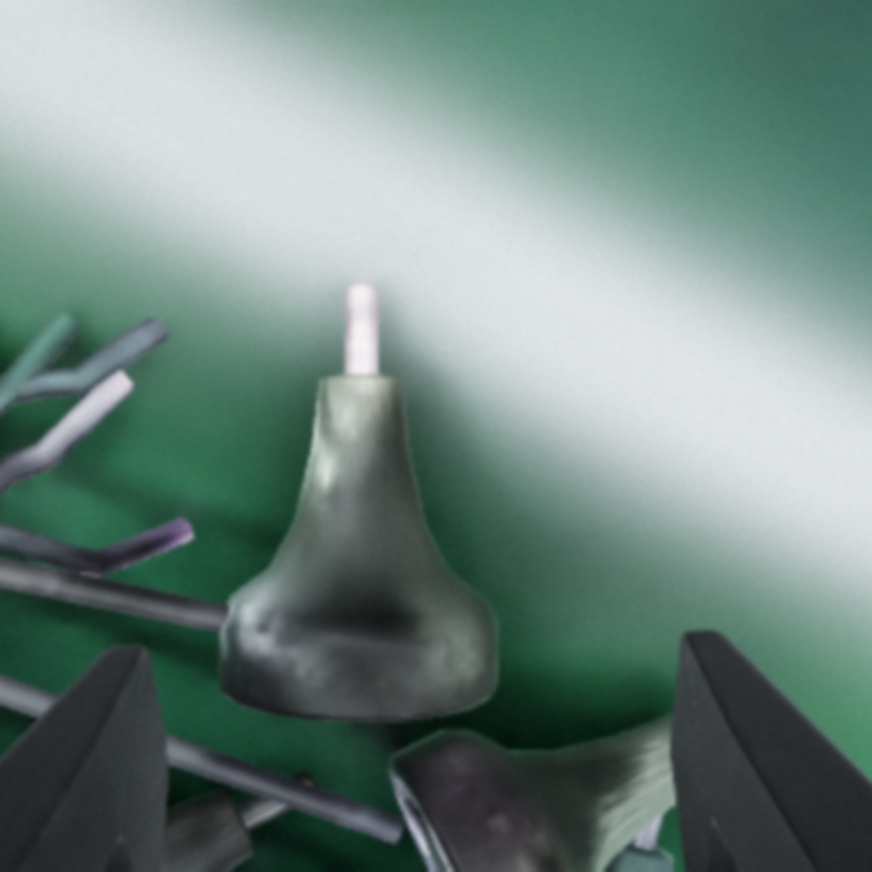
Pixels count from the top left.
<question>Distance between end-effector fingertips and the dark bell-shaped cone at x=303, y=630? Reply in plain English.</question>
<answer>The gap is 1.3 cm.</answer>
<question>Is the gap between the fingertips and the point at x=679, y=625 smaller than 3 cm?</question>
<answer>No.</answer>
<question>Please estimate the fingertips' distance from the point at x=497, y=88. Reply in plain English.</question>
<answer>Distance is 5.4 cm.</answer>
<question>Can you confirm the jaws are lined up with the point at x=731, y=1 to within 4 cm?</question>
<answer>No.</answer>
